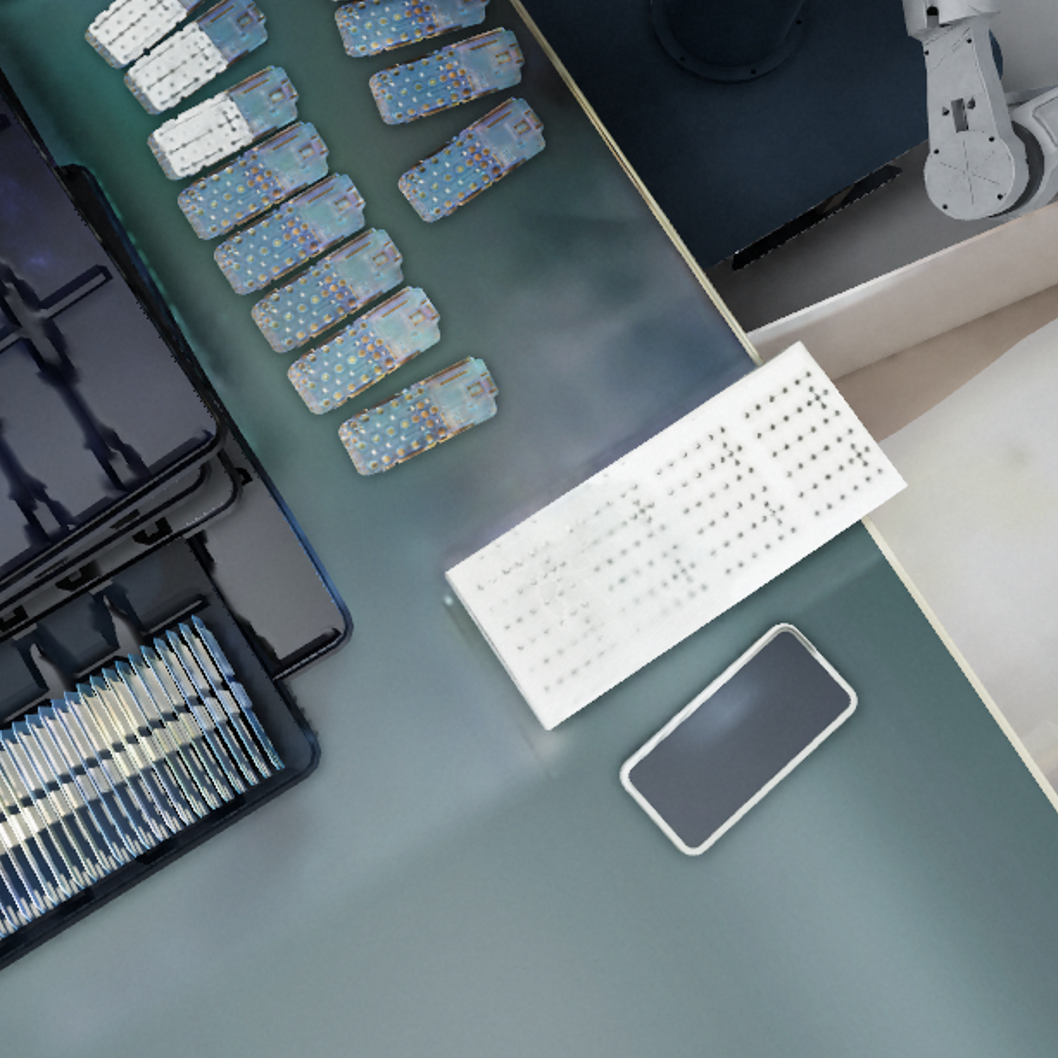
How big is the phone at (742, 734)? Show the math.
True size ≈ 17.1 cm
Opposite edges: (652, 818), (825, 659)
Apparent size = sqrt((825 - 652)^2 + (818 - 659)^2) = 235 px
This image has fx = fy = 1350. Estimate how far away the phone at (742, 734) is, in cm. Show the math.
Distance = focal length * true size / apparent size = 1350 * 17.1 / 235 = 98.2 cm
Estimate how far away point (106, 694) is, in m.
0.953
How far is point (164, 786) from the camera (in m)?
0.926
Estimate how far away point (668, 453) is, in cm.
100.3
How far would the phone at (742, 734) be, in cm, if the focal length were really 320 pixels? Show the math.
Distance = focal length * true size / apparent size = 320 * 17.1 / 235 = 23.3 cm
